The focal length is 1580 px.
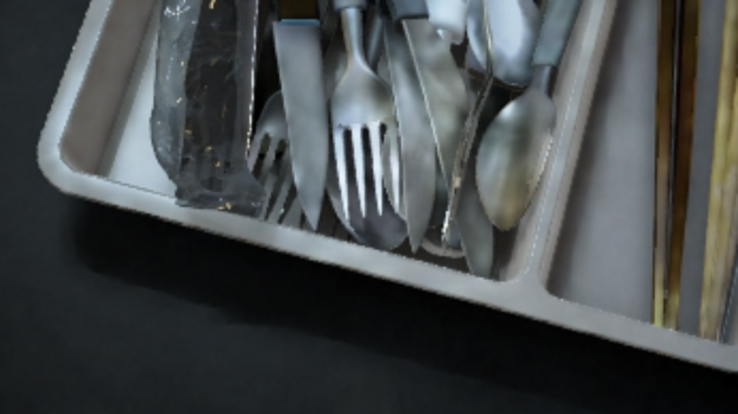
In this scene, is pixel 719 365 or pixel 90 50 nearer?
pixel 719 365

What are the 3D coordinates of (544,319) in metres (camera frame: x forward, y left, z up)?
(0.577, -0.065, -0.041)

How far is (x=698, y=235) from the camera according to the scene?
63.5 centimetres

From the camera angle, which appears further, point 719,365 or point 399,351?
point 399,351

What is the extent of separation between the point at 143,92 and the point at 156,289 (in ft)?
0.27

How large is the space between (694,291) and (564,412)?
0.07 meters

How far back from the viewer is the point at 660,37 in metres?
0.66

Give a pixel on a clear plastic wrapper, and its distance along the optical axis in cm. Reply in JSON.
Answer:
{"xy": [184, 141], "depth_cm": 60.1}

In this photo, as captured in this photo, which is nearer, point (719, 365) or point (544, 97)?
point (719, 365)

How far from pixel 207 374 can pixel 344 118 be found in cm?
11.3

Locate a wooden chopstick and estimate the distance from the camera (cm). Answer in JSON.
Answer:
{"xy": [662, 242], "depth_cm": 62.8}

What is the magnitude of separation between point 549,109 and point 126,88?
172mm

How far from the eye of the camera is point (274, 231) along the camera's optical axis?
0.59 m

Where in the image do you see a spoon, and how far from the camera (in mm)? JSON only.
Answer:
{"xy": [502, 188], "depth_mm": 614}

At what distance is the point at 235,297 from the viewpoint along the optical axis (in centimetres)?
62.8

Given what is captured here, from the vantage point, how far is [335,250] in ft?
1.92

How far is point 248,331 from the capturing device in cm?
62.4

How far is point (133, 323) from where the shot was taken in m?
0.62

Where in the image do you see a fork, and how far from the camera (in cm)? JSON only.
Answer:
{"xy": [363, 92], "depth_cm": 62.5}

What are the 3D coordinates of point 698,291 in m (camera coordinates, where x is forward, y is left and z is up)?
(0.627, -0.133, -0.034)

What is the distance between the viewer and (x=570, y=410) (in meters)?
0.61
